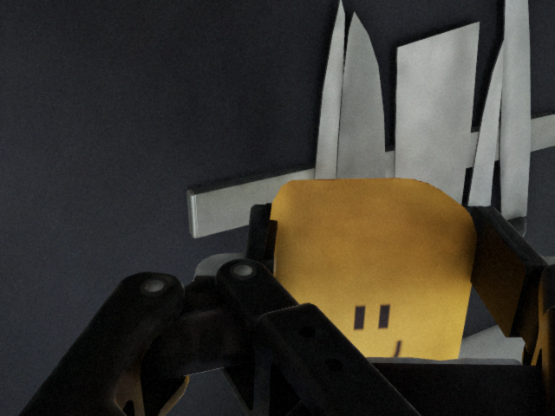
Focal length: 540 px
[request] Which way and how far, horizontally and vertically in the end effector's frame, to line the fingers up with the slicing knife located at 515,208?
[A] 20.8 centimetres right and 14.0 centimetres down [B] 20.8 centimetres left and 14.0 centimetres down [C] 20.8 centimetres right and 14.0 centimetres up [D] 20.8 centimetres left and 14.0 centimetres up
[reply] [A]
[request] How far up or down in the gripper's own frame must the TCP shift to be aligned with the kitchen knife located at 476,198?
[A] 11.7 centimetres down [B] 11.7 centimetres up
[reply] [A]
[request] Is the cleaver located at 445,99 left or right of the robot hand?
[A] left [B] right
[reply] [B]
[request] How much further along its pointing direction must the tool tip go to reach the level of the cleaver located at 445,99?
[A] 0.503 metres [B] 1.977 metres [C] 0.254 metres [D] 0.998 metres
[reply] [C]
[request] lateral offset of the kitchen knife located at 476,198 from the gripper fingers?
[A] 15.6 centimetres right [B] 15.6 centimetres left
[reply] [A]
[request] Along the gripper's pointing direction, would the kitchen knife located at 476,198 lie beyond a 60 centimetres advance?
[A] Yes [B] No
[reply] [B]
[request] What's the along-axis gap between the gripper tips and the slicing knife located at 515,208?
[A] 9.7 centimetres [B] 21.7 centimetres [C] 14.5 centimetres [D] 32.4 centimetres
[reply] [D]
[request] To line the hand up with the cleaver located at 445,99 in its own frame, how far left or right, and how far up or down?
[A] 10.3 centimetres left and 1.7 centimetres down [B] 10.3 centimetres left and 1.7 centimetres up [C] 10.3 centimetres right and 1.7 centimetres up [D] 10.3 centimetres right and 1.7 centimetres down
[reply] [D]
